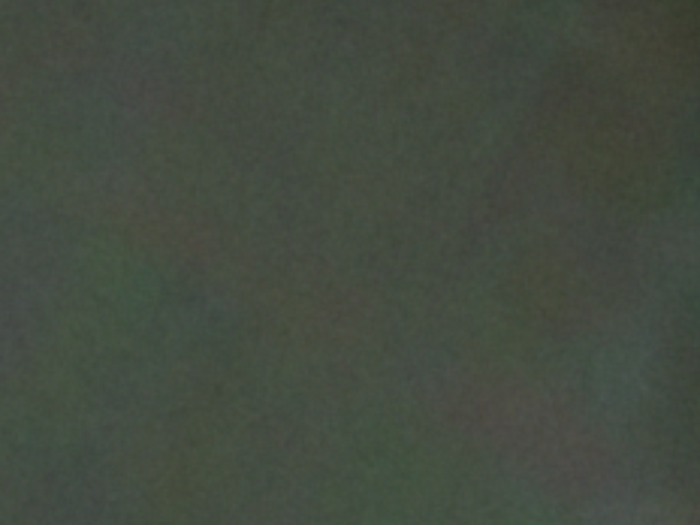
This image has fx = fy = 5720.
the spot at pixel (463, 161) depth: 73.8 centimeters
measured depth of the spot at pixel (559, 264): 73.1 centimeters
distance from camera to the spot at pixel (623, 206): 73.3 centimeters
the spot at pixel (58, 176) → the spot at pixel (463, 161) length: 5.3 centimeters
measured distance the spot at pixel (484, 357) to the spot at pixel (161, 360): 4.2 centimeters
